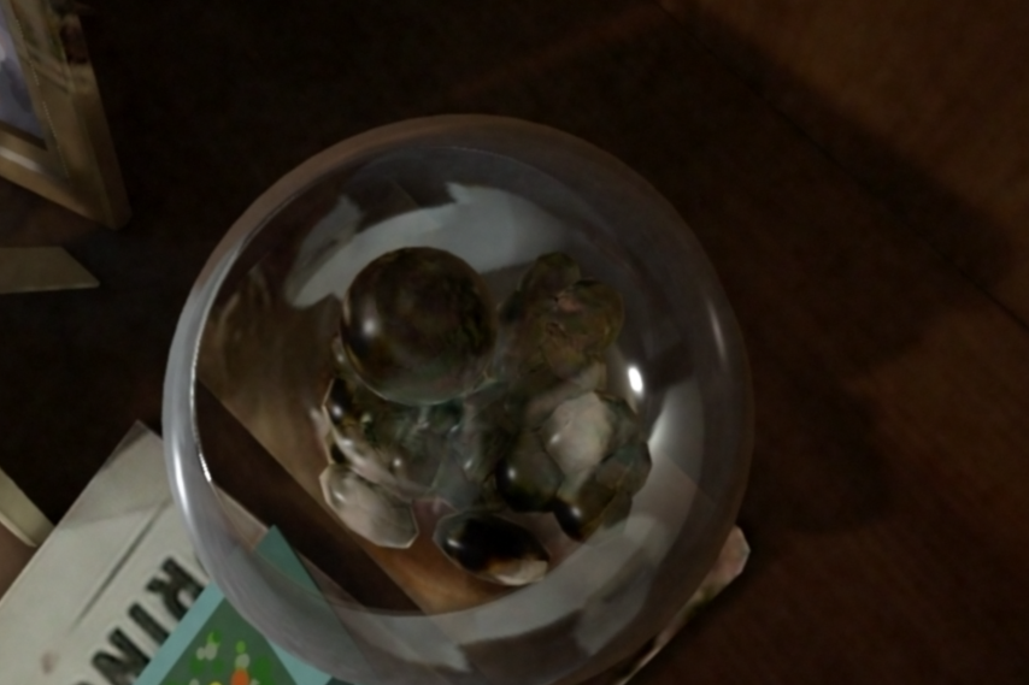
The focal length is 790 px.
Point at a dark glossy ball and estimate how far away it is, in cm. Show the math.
Location: (423, 296)
Edge pixels: (339, 326), (498, 326)
Apparent size = 498 − 339 = 159 px
Actual size ≈ 4.9 cm
Depth = focal length × actual size / apparent size = 790 × 4.9 / 159 = 24.3 cm
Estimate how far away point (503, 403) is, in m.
0.266
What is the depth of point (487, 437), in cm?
26.4
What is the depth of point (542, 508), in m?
0.260
